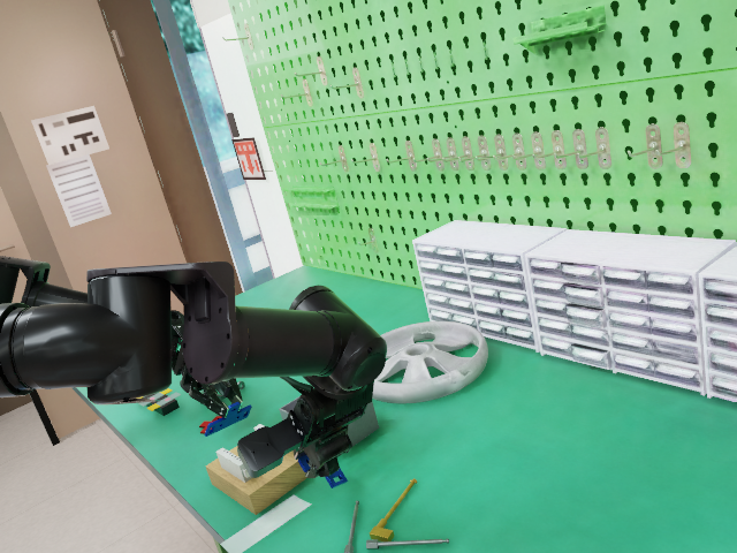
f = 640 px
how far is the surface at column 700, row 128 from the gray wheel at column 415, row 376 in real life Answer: Straight line: 68.5 cm.
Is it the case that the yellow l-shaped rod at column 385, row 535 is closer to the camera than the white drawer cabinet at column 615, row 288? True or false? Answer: True
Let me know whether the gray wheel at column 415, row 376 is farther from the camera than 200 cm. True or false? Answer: False
